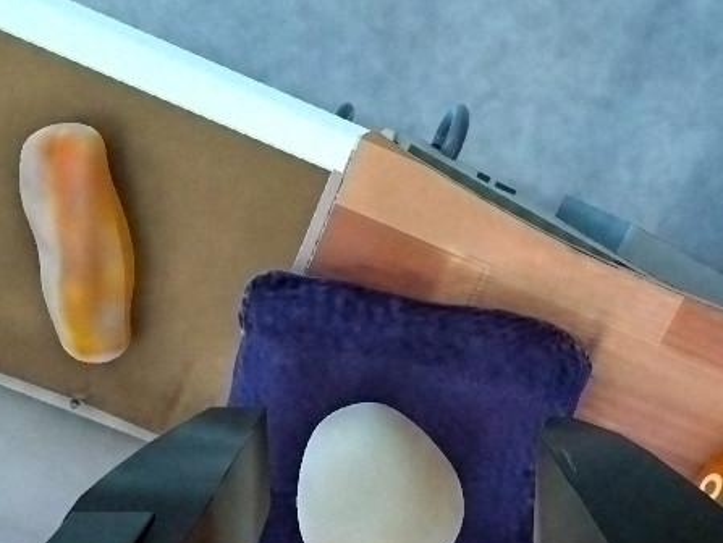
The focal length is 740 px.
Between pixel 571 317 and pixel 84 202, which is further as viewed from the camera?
pixel 84 202

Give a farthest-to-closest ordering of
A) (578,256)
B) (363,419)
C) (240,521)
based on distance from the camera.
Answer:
1. (578,256)
2. (363,419)
3. (240,521)

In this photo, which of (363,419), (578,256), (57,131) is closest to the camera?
(363,419)

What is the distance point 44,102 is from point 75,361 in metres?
0.112

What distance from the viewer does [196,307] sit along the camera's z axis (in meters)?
0.326

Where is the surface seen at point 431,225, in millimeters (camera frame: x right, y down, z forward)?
(20, -13, 217)

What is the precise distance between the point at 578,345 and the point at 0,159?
24.7cm

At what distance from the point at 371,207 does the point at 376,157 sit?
0.014 metres

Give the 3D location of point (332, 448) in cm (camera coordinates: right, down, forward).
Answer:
(-0.8, 4.6, 19.4)

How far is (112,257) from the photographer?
0.304m

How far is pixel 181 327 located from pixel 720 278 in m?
0.240

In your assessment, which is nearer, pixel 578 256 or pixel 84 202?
pixel 578 256

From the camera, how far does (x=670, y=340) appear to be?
0.221 meters

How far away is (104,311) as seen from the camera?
30.5 cm

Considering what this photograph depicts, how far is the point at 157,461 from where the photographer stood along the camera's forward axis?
0.112m

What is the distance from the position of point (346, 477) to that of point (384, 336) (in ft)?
0.142

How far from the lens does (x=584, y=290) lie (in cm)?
21.9

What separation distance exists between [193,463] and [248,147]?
21.6 cm

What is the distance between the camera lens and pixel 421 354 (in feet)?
0.712

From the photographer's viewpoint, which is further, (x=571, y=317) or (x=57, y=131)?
(x=57, y=131)

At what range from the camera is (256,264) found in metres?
0.321

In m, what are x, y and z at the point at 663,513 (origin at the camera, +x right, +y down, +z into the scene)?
(0.040, 0.032, 0.096)

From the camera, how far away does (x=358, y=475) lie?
7.49 inches
